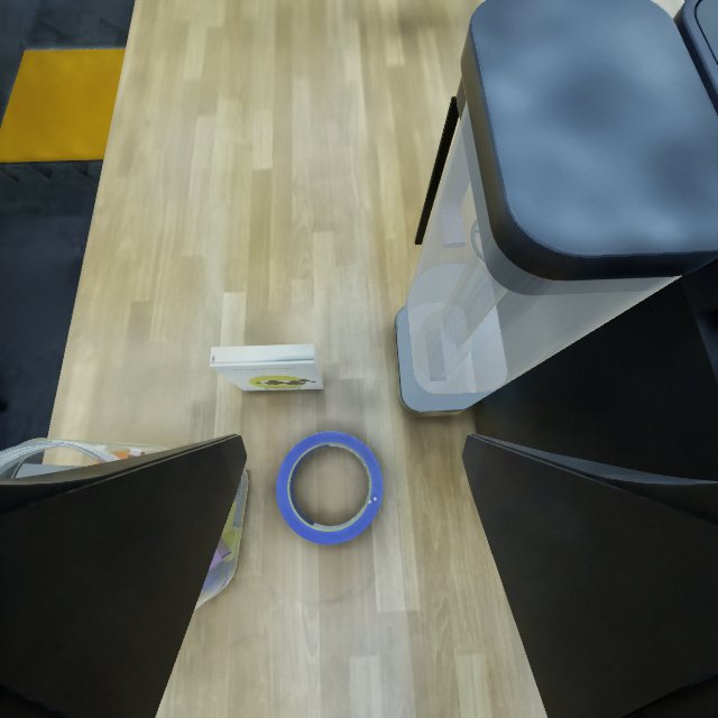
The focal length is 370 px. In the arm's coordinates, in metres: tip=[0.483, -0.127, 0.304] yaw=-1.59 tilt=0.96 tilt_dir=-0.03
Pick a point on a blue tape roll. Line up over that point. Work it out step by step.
Blue tape roll: at (367, 457)
Where the gripper would land: (354, 466)
Offset right in the image: about 0.013 m
Offset up in the image: about 0.008 m
Image right, in the arm's axes = (cos(yaw), sin(yaw)) = (cos(-1.59), sin(-1.59)) = (-0.019, -1.000)
Image up, in the arm's axes = (-sin(yaw), cos(yaw)) = (1.000, -0.019)
Move = offset right * image right + offset up * image up = 0.013 * (-0.019, -1.000) + 0.008 * (1.000, -0.019) = (0.008, -0.013) m
Target = tip + move = (0.483, -0.127) + (0.008, -0.013) = (0.491, -0.140) m
Distance to move = sqrt(0.008^2 + (-0.013)^2) = 0.015 m
Lined up already (within 0.02 m)? 0.015 < 0.02, so yes
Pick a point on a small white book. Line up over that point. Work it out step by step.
Small white book: at (251, 364)
Where the gripper would land: (354, 466)
Offset right in the image: about -0.088 m
Offset up in the image: about 0.081 m
Image right, in the arm's axes = (cos(yaw), sin(yaw)) = (cos(-1.59), sin(-1.59)) = (-0.019, -1.000)
Image up, in the arm's axes = (-sin(yaw), cos(yaw)) = (1.000, -0.019)
Move = offset right * image right + offset up * image up = -0.088 * (-0.019, -1.000) + 0.081 * (1.000, -0.019) = (0.083, 0.086) m
Target = tip + move = (0.483, -0.127) + (0.083, 0.086) = (0.566, -0.041) m
Distance to move = sqrt(0.083^2 + 0.086^2) = 0.120 m
Lined up already (within 0.02 m)? 0.120 >= 0.02, so no
